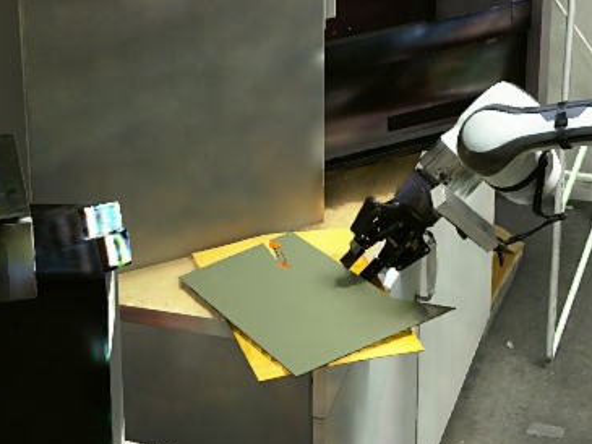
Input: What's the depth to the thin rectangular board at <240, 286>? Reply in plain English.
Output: 424 centimetres or so.
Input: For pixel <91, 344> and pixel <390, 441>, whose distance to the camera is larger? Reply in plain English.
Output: pixel <390, 441>
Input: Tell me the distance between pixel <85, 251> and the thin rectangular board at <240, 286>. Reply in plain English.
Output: ~41 centimetres
